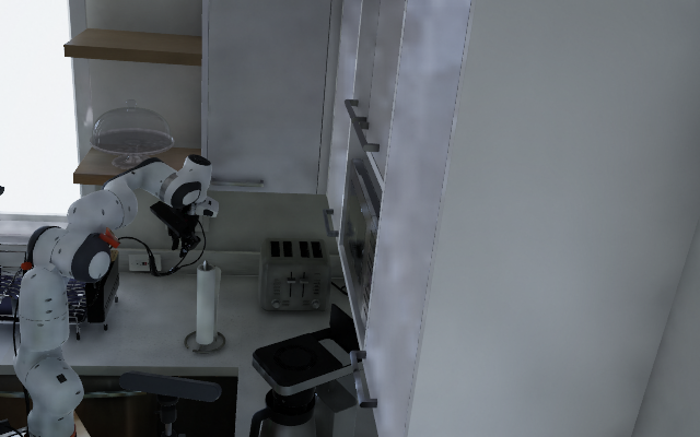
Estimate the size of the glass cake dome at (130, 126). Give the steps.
Real size ≈ 24.7 cm
Endpoints: (93, 126), (169, 126)
Size in pixels = 169 - 93 = 76 px
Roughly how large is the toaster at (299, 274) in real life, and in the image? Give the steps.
Real size ≈ 26.6 cm
Endpoints: (259, 274), (331, 275)
Size in pixels = √((331 - 259)² + (275 - 274)²) = 72 px
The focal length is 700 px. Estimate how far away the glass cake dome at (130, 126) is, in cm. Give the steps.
Distance from the camera = focal length × real size / size in pixels = 700 × 24.7 / 76 = 227.5 cm
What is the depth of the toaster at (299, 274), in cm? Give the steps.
Distance from the camera = focal length × real size / size in pixels = 700 × 26.6 / 72 = 258.6 cm
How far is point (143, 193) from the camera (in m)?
2.718
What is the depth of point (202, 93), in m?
2.259
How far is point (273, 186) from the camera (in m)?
2.414
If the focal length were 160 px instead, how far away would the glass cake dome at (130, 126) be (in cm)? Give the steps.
Distance from the camera = focal length × real size / size in pixels = 160 × 24.7 / 76 = 52.0 cm
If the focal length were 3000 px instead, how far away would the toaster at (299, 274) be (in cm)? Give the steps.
Distance from the camera = focal length × real size / size in pixels = 3000 × 26.6 / 72 = 1108.3 cm
